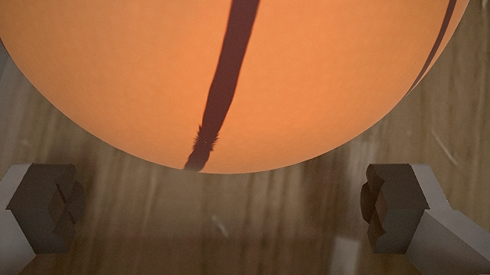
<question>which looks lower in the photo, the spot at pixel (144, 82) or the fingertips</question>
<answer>the fingertips</answer>
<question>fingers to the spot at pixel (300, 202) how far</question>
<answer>around 1.9 inches</answer>
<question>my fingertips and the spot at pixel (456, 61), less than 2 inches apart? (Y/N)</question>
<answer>N</answer>
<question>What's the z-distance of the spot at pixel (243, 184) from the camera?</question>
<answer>around 6.0 inches</answer>
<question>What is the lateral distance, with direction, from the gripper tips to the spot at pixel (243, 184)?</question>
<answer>right 0.2 inches</answer>
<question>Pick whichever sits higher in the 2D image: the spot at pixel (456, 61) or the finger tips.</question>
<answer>the spot at pixel (456, 61)</answer>
